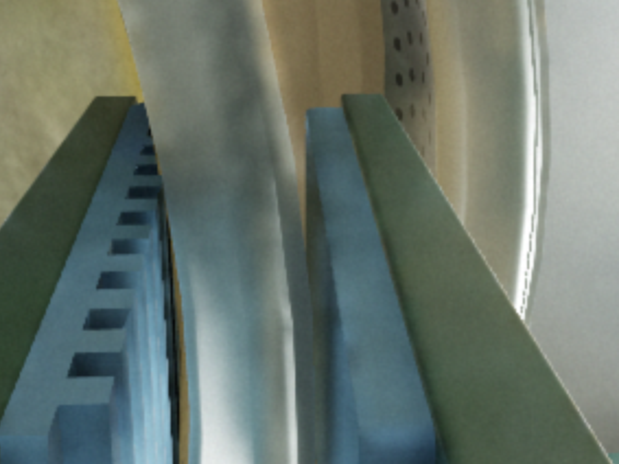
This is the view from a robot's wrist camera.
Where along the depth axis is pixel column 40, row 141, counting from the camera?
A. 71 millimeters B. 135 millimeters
B
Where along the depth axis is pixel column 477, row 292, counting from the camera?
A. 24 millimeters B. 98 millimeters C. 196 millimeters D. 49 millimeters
D
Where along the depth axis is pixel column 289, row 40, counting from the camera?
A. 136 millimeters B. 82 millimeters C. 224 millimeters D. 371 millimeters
B
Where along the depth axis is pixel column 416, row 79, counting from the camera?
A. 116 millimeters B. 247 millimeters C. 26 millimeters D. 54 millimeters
A
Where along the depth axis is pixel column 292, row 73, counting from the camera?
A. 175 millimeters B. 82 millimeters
B
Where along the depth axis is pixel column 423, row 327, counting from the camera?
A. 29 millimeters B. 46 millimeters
B
